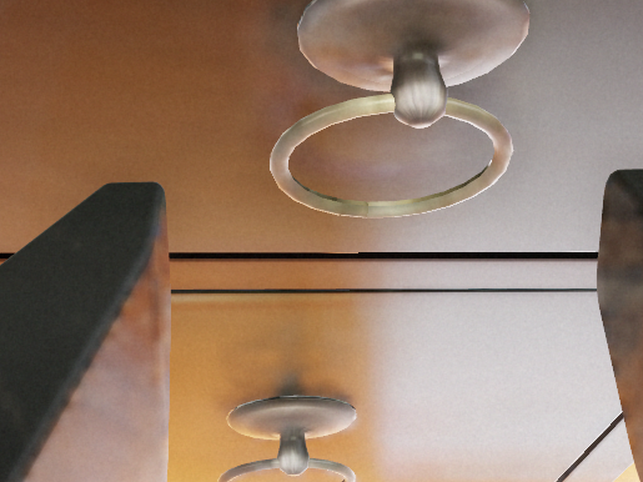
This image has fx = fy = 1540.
> I want to know how far the point at [281, 197] is from the camera. Measure in m. Use a full sentence.
The point at [281, 197] has a depth from the camera of 0.137m.
> Which has more distance from the camera: the point at [345, 24] or the point at [272, 408]? Use a full sentence.
When the point at [272, 408] and the point at [345, 24] are compared by camera distance, the farther is the point at [272, 408].
> What's the straight distance from the point at [593, 383] over to the point at [281, 197] in m? Use a full sentence.
The vector from the point at [593, 383] to the point at [281, 197] has a length of 0.071m.
> How far does the camera sit from the point at [20, 392] in m? Use a full sentence.
The depth of the point at [20, 392] is 0.072m.
> The point at [60, 425] is how far from the camera in m? Use a full sentence.
The point at [60, 425] lies at roughly 0.071m from the camera.
> Straight-line distance, the point at [490, 395] to the point at [60, 425] in m? Use a full sentence.
The direct distance between the point at [490, 395] and the point at [60, 425] works out to 0.130m.
> Could you estimate how far the point at [593, 383] is from the camera in m? Use a full sentence.
The range from the camera to the point at [593, 383] is 0.193m.
> What depth would a depth sensor at the camera report for the point at [490, 395] in m? Use a full sentence.
In camera coordinates, the point at [490, 395] has a depth of 0.196m.
